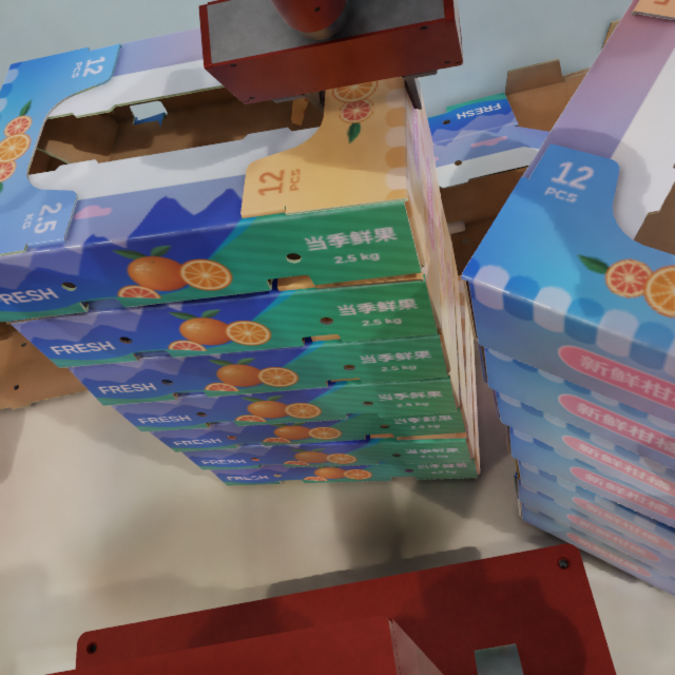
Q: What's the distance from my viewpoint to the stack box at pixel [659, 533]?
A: 74.7 cm
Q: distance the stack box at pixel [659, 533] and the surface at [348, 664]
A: 60.8 cm
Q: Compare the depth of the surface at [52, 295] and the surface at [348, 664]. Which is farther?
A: The surface at [52, 295]
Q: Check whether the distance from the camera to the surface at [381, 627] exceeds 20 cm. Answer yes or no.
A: Yes
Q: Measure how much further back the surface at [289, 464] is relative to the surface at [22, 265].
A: 44.1 cm
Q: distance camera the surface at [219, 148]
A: 60.0 cm
